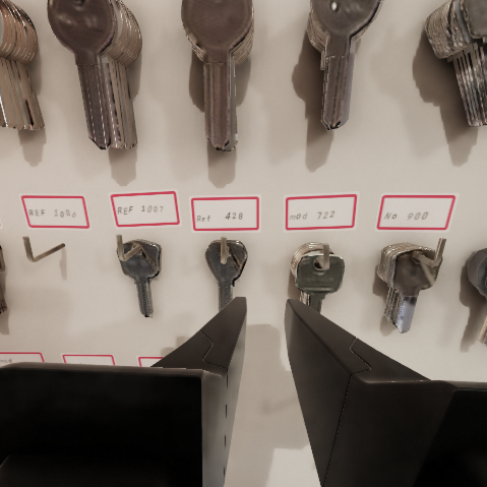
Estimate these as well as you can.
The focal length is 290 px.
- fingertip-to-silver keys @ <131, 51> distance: 12 cm.
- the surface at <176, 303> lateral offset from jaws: 5 cm to the left.
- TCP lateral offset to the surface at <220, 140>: 2 cm to the left.
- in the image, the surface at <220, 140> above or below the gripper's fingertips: Above.
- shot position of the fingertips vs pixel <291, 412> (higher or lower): Higher.
